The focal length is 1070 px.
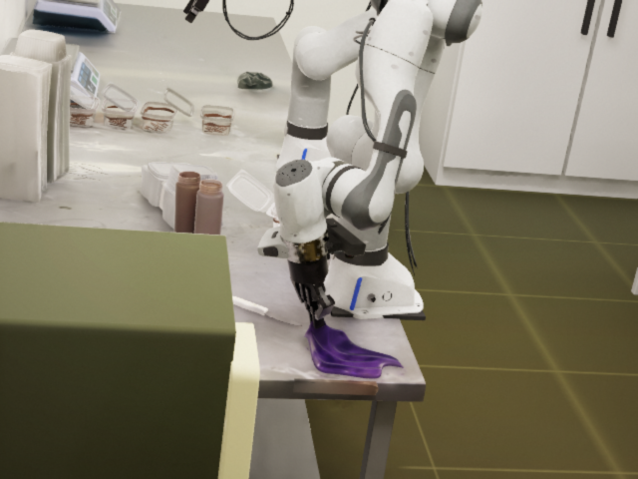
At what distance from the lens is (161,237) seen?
4.491 feet

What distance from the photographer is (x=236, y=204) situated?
2723mm

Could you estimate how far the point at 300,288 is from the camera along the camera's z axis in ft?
6.770

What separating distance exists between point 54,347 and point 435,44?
1.167m

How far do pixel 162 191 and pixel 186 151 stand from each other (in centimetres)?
44.0

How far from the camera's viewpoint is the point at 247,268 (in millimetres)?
2390

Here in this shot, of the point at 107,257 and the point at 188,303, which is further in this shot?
the point at 107,257

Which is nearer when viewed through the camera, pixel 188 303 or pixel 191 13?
pixel 188 303

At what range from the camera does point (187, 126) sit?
3231mm

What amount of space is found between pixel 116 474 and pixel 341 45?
1.759 m

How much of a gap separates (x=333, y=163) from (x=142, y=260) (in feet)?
2.388

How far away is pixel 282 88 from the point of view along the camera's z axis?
372.3cm

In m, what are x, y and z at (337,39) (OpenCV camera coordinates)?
(0.048, -0.522, 2.799)

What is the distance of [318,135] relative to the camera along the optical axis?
292.5 cm

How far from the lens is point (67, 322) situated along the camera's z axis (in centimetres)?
114.4

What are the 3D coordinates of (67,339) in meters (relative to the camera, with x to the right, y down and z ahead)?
(-0.270, 0.107, 1.149)
